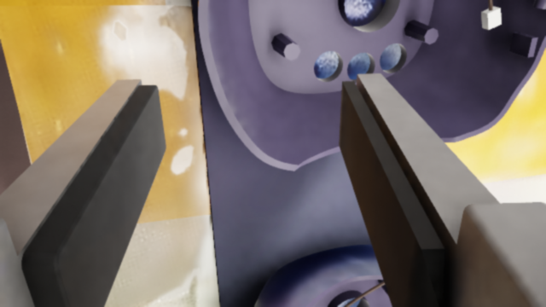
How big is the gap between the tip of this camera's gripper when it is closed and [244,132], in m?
0.04

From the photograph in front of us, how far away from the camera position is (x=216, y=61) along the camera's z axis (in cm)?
12.0

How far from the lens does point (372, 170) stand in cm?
5.8

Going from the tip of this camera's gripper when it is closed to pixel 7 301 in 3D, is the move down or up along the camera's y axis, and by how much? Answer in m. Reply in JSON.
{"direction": "down", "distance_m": 0.019}

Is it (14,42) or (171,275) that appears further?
(171,275)

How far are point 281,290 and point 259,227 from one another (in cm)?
2.6

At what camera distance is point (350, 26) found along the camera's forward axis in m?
0.16

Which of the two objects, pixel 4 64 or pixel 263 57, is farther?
pixel 4 64

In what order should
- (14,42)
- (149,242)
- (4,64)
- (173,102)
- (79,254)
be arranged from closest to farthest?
1. (79,254)
2. (14,42)
3. (173,102)
4. (149,242)
5. (4,64)

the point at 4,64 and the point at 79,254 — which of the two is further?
the point at 4,64

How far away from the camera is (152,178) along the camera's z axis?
0.07 m

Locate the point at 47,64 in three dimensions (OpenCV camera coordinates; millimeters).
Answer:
(-69, -27, 144)

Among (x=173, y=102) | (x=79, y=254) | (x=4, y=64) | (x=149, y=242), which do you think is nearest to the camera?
(x=79, y=254)

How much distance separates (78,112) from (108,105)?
3.62 inches

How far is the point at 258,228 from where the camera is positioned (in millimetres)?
193

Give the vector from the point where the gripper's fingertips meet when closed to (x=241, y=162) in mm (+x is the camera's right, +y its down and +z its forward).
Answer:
(-8, 10, 94)

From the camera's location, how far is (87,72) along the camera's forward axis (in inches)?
5.84

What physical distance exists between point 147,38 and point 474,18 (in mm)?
110

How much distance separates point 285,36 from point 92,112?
0.315ft

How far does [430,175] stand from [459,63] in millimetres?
131

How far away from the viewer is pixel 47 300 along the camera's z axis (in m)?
0.04

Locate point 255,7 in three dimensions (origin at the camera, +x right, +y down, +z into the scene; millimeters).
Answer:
(-6, -46, 149)

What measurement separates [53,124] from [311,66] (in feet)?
0.29

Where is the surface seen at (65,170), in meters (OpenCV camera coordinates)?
(-0.023, 0.002, 0.052)

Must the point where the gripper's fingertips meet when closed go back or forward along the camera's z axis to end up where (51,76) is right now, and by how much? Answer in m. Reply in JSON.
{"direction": "forward", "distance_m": 0.063}

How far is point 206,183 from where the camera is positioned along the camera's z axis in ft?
0.59

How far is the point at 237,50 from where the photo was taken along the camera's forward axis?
146 mm
